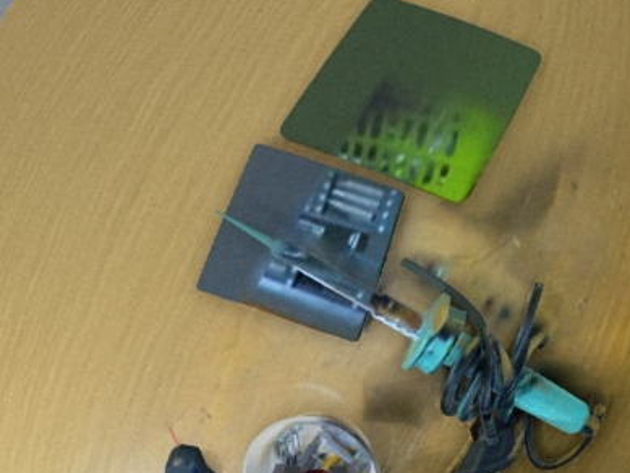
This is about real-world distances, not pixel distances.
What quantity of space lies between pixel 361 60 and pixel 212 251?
0.146 meters

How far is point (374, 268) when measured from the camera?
8.45 inches

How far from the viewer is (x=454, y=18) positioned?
239 millimetres

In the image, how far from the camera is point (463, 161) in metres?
0.222

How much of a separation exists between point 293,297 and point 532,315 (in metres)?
0.125

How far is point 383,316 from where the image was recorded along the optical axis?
196 millimetres

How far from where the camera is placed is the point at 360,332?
0.210 meters

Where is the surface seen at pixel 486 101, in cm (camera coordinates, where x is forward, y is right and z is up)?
(22.6, 10.1, 8.1)

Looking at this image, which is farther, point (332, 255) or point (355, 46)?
point (355, 46)

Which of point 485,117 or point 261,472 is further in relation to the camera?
point 485,117

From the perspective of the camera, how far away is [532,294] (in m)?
0.200

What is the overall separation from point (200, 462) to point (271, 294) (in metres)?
0.111

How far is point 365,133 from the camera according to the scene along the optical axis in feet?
0.769

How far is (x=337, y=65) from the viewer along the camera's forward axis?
0.246 meters

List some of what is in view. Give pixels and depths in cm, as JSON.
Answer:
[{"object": "soldering iron", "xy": [510, 436], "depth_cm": 18.0}, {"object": "translucent plastic cup", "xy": [263, 467], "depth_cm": 20.2}, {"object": "flat green panel", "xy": [404, 80], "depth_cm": 23.7}]

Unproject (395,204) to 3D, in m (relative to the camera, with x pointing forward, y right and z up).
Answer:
(0.219, 0.043, 0.017)

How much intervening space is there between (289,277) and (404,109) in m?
0.117
